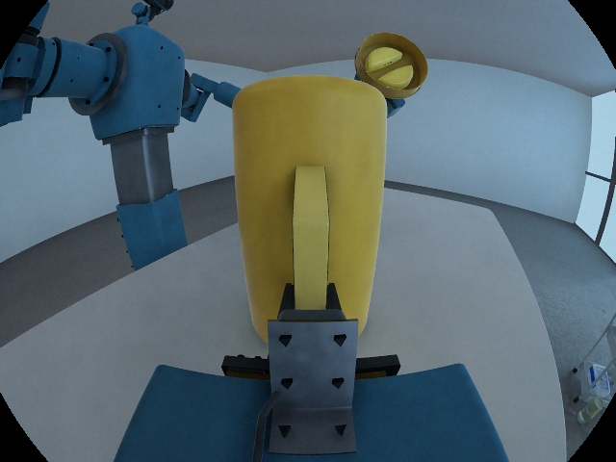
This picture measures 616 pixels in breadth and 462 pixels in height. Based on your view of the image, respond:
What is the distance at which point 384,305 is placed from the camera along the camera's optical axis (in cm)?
31.8

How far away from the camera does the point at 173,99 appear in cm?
47.4

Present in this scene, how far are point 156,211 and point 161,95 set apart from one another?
0.899 feet

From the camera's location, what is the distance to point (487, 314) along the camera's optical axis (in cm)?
27.4

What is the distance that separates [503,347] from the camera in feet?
0.694

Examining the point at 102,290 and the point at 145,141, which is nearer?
the point at 102,290

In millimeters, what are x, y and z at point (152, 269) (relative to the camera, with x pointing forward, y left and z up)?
(392, 301, -74)

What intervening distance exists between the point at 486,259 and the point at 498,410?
362 millimetres

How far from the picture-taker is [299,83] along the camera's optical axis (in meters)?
0.134

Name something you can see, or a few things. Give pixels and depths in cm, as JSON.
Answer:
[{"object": "yellow jug lid", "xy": [373, 49], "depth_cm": 38.6}]

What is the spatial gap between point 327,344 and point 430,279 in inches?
14.54

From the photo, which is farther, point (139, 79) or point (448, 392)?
point (139, 79)

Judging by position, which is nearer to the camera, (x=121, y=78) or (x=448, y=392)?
(x=448, y=392)

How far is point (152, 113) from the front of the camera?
39.7 cm

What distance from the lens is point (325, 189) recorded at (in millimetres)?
139

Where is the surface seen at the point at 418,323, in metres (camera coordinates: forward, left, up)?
(0.278, -0.146, -0.123)

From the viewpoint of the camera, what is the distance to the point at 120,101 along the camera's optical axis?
33.4 cm

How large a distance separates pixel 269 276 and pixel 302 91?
5.70 inches
